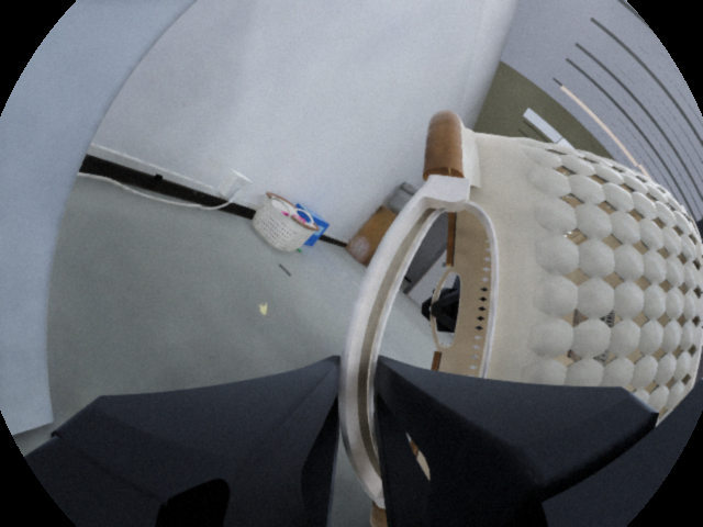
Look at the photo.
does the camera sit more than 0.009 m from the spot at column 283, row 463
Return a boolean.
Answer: true
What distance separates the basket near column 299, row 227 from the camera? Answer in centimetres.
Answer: 97.9
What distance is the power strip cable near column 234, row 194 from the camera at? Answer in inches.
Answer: 31.7
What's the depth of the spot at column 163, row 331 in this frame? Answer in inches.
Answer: 11.8
